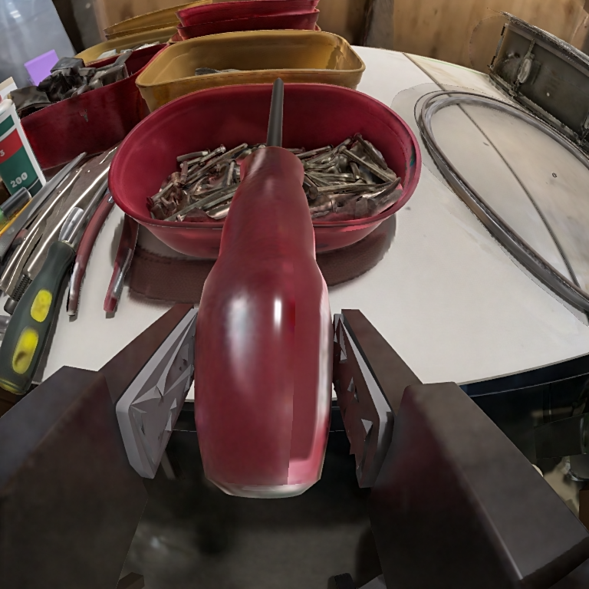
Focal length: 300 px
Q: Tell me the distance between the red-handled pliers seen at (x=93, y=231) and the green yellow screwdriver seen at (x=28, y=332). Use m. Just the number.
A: 0.097
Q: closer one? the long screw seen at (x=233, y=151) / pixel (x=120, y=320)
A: pixel (x=120, y=320)
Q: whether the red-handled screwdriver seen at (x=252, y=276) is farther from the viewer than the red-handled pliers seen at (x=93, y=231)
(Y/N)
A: N
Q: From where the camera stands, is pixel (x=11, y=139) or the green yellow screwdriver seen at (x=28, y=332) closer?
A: green yellow screwdriver seen at (x=28, y=332)
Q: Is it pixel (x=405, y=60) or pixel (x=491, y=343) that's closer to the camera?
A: pixel (x=491, y=343)
